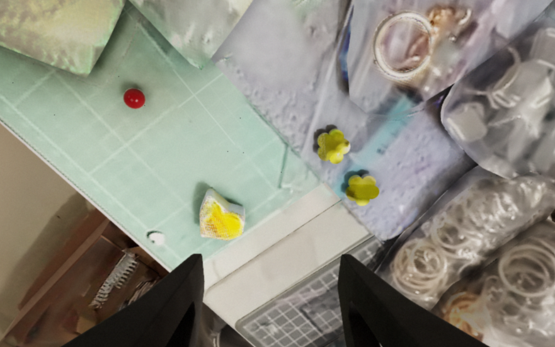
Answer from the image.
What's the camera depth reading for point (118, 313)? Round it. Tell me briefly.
Roughly 7cm.
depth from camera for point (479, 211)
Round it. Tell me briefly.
Roughly 20cm from the viewpoint.
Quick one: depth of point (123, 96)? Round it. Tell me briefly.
About 18cm.
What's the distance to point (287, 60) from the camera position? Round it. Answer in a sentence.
It's about 18cm away.
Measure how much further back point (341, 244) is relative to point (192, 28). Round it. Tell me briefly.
Approximately 8cm.
